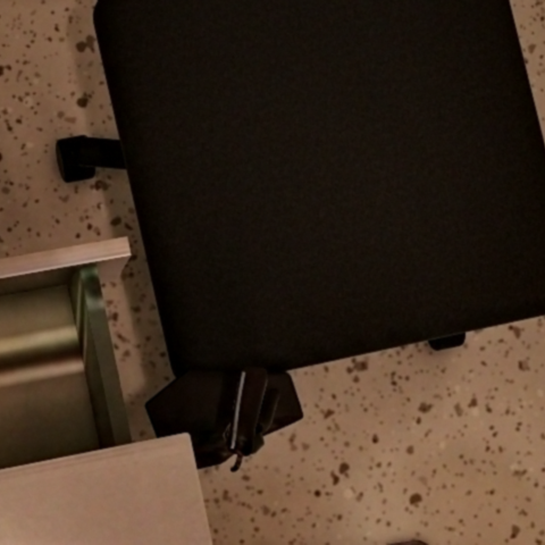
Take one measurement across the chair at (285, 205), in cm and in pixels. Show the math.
True size: about 45.6 cm
Edges: (143, 241), (544, 142)
Size in the image = sqrt((544 - 143)^2 + (241 - 142)^2) = 413 px
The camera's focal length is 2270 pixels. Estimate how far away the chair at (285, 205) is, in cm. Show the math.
Depth = focal length * true size / size in the image = 2270 * 45.6 / 413 = 250.6 cm
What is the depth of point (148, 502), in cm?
194.5
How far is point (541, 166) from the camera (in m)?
2.48
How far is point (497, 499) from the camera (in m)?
2.90
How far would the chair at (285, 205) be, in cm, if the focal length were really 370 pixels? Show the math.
Depth = focal length * true size / size in the image = 370 * 45.6 / 413 = 40.9 cm
